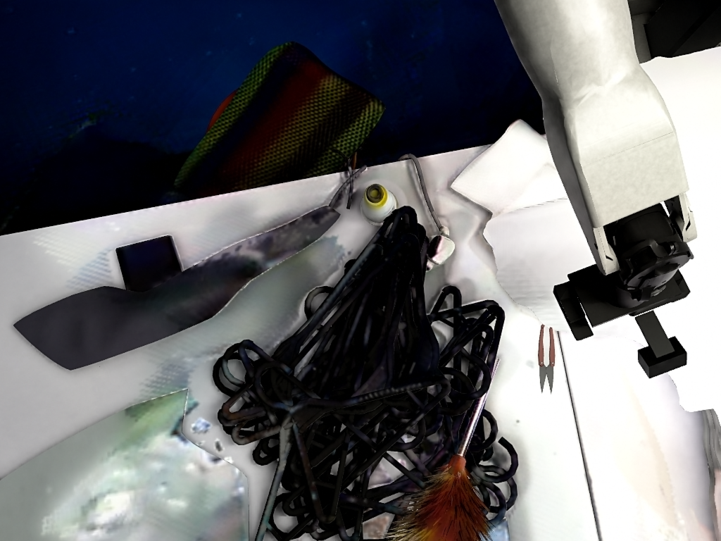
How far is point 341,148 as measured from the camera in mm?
1467

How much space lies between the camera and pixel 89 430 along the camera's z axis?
4.055ft

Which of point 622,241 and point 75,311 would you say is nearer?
point 622,241

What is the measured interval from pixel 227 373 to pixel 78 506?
0.326 m

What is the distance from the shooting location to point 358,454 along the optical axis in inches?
46.76

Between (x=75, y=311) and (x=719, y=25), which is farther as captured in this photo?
(x=719, y=25)

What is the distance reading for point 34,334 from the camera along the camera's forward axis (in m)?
1.250

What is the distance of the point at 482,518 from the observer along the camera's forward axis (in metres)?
1.096

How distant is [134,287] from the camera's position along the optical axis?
1.247 metres

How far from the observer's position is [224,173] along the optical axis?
58.28 inches

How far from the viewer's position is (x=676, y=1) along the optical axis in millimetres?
1652

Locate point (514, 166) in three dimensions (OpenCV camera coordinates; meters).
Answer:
(0.244, -0.164, 1.181)

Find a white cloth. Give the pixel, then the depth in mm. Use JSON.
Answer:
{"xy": [508, 168], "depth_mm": 1182}

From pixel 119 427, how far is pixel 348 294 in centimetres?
44.0

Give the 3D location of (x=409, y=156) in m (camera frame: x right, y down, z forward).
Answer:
(0.081, -0.187, 1.228)

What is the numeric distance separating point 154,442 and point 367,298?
0.425 metres

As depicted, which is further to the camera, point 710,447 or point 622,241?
point 710,447

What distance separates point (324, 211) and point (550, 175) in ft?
1.201

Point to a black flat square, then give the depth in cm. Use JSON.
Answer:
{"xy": [165, 263], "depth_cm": 124.5}

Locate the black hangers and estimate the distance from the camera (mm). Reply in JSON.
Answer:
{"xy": [419, 364], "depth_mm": 1138}
